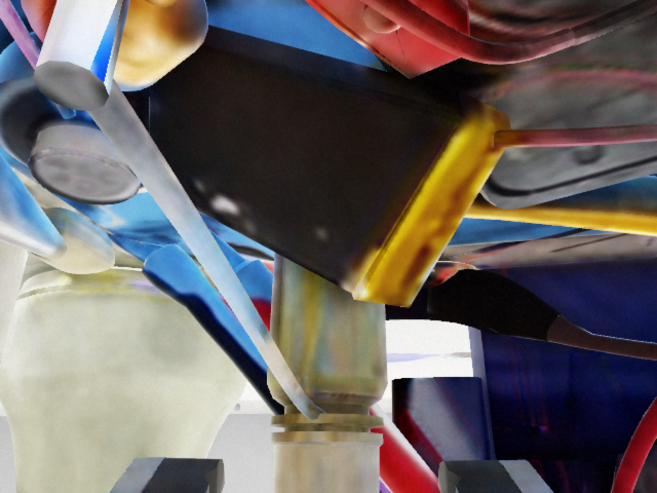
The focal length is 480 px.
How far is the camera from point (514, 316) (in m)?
0.12

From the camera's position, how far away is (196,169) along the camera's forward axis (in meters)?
0.06

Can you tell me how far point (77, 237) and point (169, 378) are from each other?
0.194 ft

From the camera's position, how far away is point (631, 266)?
0.455ft

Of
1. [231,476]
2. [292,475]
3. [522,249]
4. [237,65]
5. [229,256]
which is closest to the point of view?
[237,65]

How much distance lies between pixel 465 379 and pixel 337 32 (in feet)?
0.33

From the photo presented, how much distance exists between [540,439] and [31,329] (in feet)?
0.47

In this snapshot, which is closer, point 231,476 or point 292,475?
point 292,475

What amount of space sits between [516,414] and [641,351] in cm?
4.0

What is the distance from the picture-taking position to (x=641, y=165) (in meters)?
0.07

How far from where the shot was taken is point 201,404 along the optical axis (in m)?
0.15

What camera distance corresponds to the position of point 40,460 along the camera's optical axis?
0.443 ft

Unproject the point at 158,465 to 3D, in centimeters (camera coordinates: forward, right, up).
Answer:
(7.9, -2.8, -3.6)

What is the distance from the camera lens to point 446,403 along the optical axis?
13.1 centimetres

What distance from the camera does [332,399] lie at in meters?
0.08

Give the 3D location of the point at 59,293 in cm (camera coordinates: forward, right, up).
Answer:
(14.1, -7.9, -1.4)

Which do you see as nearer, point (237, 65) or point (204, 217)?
point (237, 65)
